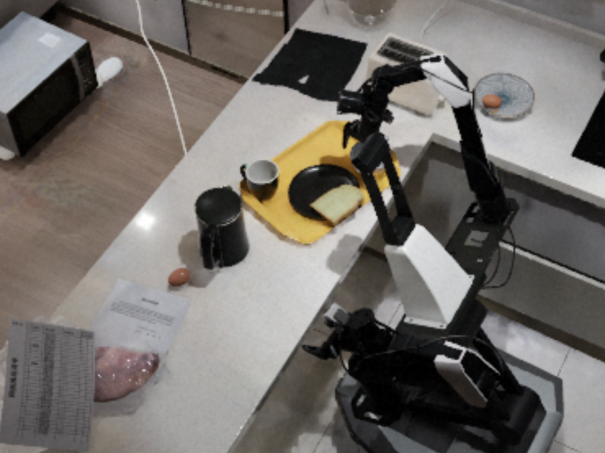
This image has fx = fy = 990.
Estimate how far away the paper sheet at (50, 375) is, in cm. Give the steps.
Physical span ≈ 29.5 cm
Opposite edges: (43, 447), (55, 325)
Apparent span = √((55 - 43)² + (447 - 325)²) = 123 px
Depth = focal length × physical span / apparent span = 990 × 29.5 / 123 = 237.4 cm
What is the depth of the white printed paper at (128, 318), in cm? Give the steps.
Physical span ≈ 21.1 cm
Opposite edges: (100, 310), (176, 332)
Apparent span = √((176 - 100)² + (332 - 310)²) = 79 px
Depth = focal length × physical span / apparent span = 990 × 21.1 / 79 = 264.4 cm
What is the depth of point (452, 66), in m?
2.496
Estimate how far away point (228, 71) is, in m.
4.222
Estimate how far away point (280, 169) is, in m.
2.841
